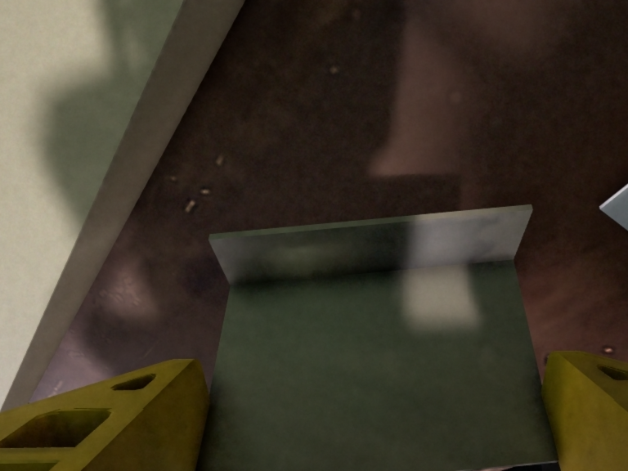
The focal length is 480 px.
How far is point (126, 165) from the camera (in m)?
0.142
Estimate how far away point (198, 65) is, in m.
0.135
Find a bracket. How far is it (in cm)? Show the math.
Pixel: (364, 374)
Endpoints: (215, 364), (530, 334)
Size in the image = √((530 - 215)² + (364 - 334)²) = 316 px
Physical size ≈ 6.8 cm
Distance from the camera = focal length × physical size / size in the image = 480 × 6.8 / 316 = 10.3 cm
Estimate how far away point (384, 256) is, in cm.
11.0
